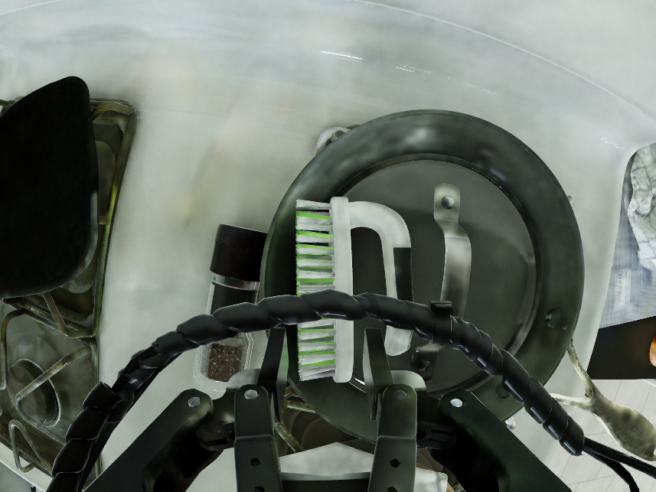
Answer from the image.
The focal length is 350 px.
Is the white checked cloth at pixel x=654, y=224 at a shallower depth than the white scrubbing brush at pixel x=370, y=213? True or false?
false

Compared with the spot at x=210, y=332, is the spot at x=134, y=164 farther from the camera? True or false?
true

I need to know which is nearer the camera, the spot at x=248, y=487 or the spot at x=344, y=464.
spot at x=248, y=487

which one is more distant the grate at pixel x=64, y=327 or the spot at x=401, y=379
grate at pixel x=64, y=327

